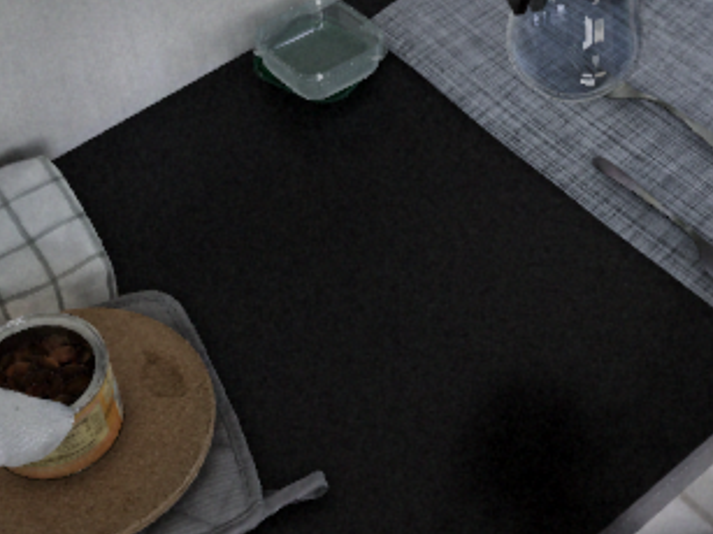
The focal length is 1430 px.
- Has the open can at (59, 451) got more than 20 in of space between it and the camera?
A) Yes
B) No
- A
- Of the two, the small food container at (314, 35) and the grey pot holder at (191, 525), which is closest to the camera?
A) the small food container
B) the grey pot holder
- B
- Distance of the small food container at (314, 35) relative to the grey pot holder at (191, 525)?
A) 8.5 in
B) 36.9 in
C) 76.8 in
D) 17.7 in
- D
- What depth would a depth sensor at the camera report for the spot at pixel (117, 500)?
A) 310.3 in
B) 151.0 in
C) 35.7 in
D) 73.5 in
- C
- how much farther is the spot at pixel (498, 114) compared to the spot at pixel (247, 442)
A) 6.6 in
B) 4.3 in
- A
